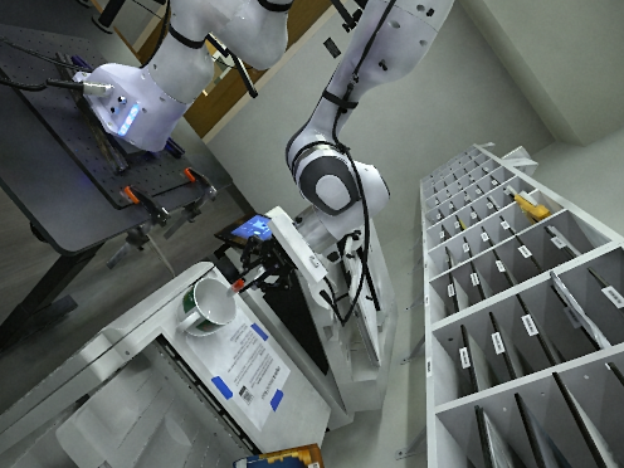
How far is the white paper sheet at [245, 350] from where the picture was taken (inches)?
It's about 36.0 in away.
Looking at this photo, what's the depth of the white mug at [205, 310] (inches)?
34.3 in from the camera.
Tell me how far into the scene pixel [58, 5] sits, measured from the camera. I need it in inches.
35.6 in.
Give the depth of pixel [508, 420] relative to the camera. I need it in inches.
I'd estimate 23.0 in.
